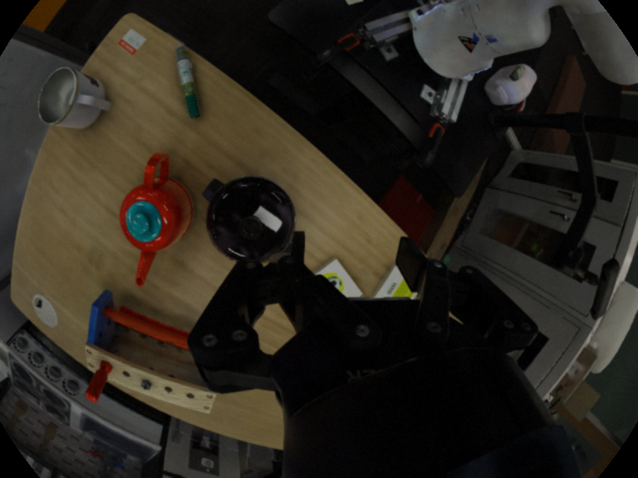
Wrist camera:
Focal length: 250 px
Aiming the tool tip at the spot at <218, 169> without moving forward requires 7 inches left and 1 inch up.
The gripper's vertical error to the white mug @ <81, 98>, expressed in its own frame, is 7 inches up.
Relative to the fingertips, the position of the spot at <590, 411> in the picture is lower.
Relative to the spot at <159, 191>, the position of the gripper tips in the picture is lower.
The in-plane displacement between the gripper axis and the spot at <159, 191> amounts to 9 inches left and 0 inches up.
